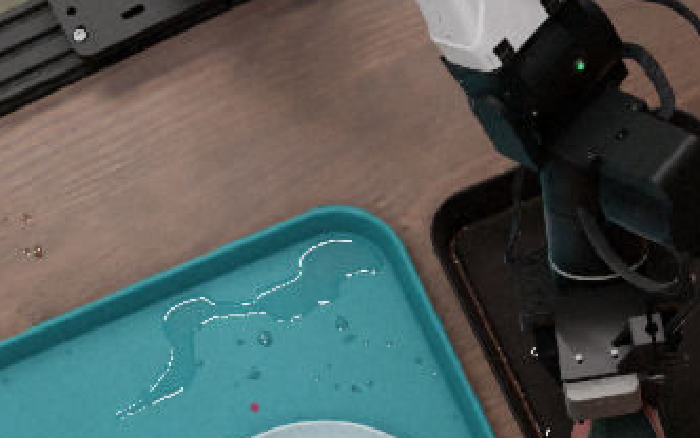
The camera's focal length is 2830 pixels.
Find the distance between the spot at pixel <45, 283> and the camera. Answer in cm. Leave out the unit.
=> 182
The spot at pixel <117, 62> is how far from the camera (cm)? Leave out the unit.
=> 187
Camera-to-spot at pixel <380, 426> range (cm)? Leave out the unit.
=> 175
Depth of the spot at pixel <15, 137> from the viewer (cm)? Leave out the unit.
=> 186
camera to the spot at pixel <51, 57> distance pls
Answer in cm. Leave out the unit.
=> 186
I'd like the distance from the camera to the spot at pixel <154, 268>. Answer in cm. Leave out the unit.
=> 181
What's the distance from my viewpoint to the spot at pixel <262, 209> (cm)? Leave out the unit.
=> 182
